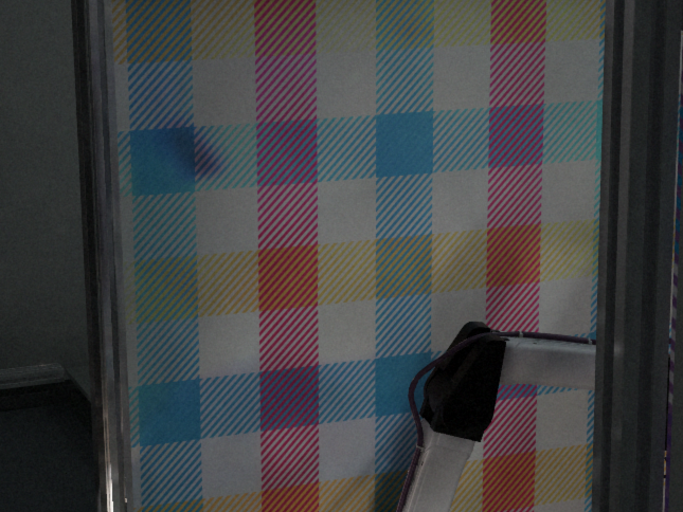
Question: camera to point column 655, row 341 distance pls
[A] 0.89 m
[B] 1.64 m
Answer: [A]

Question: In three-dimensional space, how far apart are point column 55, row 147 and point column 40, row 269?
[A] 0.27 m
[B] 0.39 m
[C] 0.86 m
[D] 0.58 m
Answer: [A]

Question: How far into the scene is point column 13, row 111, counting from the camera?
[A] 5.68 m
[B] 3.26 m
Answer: [B]

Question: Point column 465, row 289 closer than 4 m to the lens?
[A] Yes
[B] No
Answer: [A]

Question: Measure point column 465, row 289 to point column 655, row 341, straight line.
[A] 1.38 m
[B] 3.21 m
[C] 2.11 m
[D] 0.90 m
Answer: [A]

